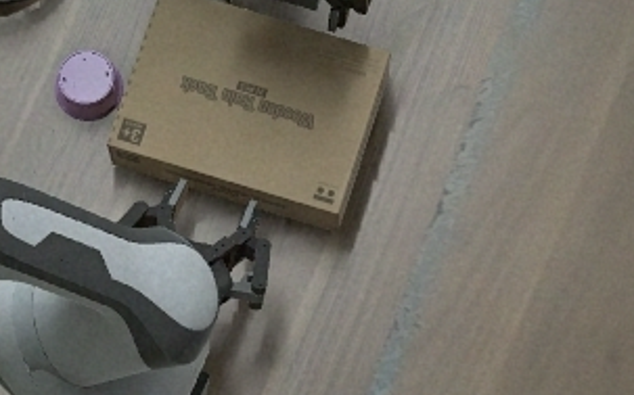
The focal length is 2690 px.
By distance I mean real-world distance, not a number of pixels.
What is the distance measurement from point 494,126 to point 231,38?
0.236 m

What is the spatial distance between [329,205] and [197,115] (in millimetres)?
133

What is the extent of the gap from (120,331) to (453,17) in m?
0.542

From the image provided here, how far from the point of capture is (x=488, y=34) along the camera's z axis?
7.535 feet

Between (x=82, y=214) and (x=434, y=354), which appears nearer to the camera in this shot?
(x=82, y=214)

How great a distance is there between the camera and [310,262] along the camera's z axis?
224.4 cm

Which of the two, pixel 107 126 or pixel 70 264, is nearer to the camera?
pixel 70 264

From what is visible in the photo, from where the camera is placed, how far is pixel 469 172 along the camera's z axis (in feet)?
7.429

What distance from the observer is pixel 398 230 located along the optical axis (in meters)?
2.251

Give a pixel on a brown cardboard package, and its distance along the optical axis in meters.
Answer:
(296, 93), 2.220 meters

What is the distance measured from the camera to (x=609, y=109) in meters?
2.279

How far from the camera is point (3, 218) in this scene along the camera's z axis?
5.889 feet

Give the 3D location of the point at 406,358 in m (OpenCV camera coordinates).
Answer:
(0.074, 0.133, 2.223)

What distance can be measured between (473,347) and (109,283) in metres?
0.465

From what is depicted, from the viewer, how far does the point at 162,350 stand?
1.893m

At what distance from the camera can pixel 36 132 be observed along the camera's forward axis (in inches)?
89.56

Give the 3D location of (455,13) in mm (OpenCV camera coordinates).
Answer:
(118, -157, 2302)
